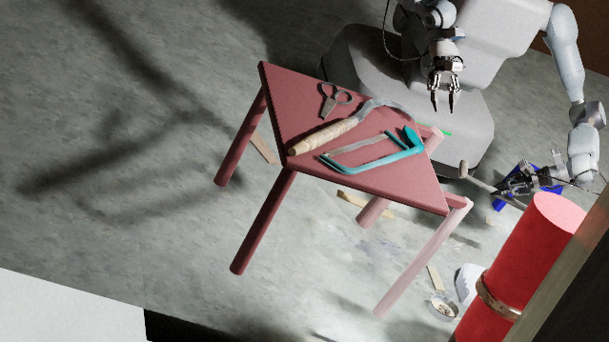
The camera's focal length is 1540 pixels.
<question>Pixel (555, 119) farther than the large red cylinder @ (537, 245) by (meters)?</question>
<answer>Roughly 2.13 meters</answer>
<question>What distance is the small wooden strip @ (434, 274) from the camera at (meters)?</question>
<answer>Roughly 4.96 meters</answer>
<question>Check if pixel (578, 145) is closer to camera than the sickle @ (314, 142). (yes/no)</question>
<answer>No</answer>
